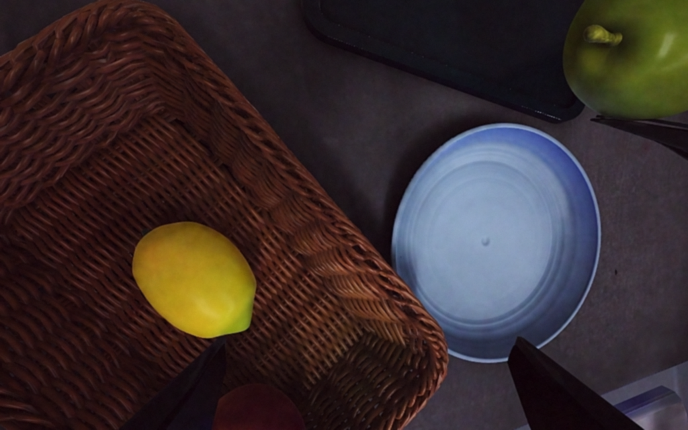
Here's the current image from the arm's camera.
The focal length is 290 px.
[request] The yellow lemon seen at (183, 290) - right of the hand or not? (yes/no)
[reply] no
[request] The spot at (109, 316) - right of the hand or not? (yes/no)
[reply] no
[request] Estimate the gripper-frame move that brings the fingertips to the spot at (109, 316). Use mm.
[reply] left: 164mm, then down: 70mm, then forward: 84mm
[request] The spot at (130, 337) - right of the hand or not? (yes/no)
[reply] no
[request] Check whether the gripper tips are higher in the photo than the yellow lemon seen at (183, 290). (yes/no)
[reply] no
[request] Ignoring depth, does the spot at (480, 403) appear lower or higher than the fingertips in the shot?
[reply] lower
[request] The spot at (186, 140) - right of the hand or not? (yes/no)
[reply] no
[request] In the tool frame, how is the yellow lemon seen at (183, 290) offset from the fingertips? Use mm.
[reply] left: 92mm, then down: 25mm, then forward: 58mm
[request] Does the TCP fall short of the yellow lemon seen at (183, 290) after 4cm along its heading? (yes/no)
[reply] yes
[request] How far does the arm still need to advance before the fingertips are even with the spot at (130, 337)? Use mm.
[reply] 81mm
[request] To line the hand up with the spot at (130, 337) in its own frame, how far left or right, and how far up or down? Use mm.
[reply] left: 154mm, then down: 86mm
